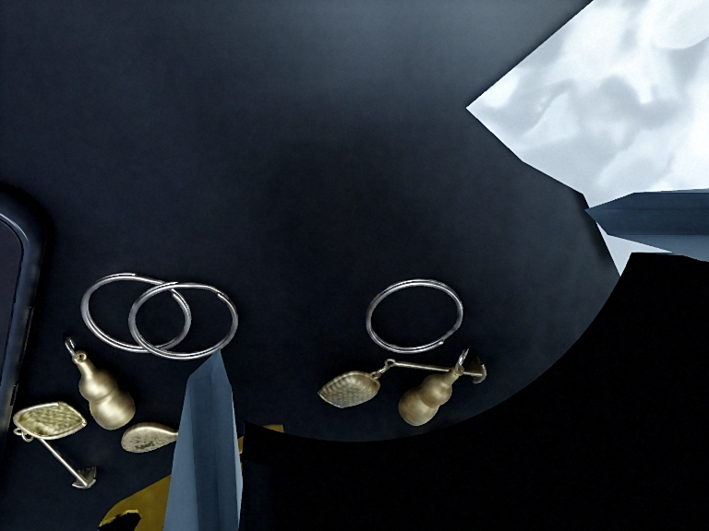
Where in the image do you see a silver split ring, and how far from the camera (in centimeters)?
(89,318), 13.3 centimeters

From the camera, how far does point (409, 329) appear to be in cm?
14.8

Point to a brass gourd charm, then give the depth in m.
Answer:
[416, 400], 0.154 m

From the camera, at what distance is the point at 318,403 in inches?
6.48

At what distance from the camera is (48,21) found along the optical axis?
0.305 feet

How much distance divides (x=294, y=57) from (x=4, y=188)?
0.071m

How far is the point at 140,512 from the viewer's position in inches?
3.19

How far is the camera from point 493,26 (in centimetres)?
9.9

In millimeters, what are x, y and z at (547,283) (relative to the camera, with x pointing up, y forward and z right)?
(-5, 141, 55)

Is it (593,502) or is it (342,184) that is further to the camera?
(342,184)

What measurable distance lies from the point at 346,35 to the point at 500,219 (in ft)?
0.195

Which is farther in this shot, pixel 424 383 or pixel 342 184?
pixel 424 383

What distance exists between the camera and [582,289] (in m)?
0.143

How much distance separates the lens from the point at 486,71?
0.342ft

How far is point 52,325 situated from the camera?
13.7 cm

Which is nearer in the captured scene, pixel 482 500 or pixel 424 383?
pixel 482 500

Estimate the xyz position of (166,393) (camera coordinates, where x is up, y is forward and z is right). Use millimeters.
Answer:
(-40, 156, -59)

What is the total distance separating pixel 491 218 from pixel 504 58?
0.039m

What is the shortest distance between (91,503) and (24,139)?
0.489 ft
